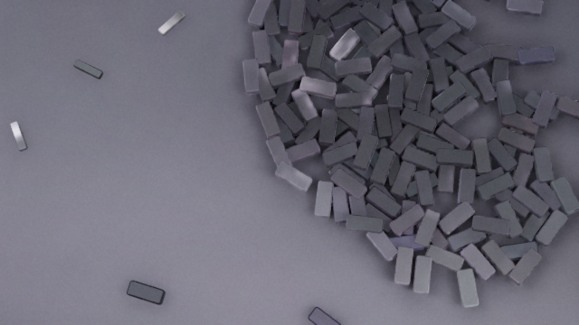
Q: The spot at (106, 315) and the spot at (268, 75): distance? (Unit: m) Leave out the unit.
A: 0.073
Q: Measure the straight-line distance from the spot at (196, 199) to the spot at (260, 1). (Unit: m) Leave out the unit.
A: 0.054
Q: Work out how far the spot at (407, 27) is from the spot at (509, 37). (Unit: m) Leave out the unit.
A: 0.026
Q: What's the z-distance of the spot at (268, 75) from the camera? (Unit: m) Leave out the unit.
A: 0.263
